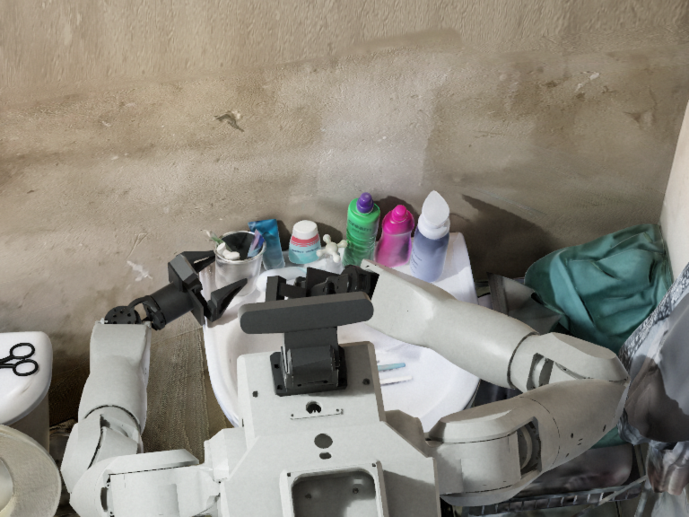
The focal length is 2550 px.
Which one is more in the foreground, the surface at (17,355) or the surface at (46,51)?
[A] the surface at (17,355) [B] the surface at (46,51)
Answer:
B
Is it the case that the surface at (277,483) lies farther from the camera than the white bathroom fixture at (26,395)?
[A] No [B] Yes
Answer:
A
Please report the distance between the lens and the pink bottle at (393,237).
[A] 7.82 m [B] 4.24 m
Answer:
B
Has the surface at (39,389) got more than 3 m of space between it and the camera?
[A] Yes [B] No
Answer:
A
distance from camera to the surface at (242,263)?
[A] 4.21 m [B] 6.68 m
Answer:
A
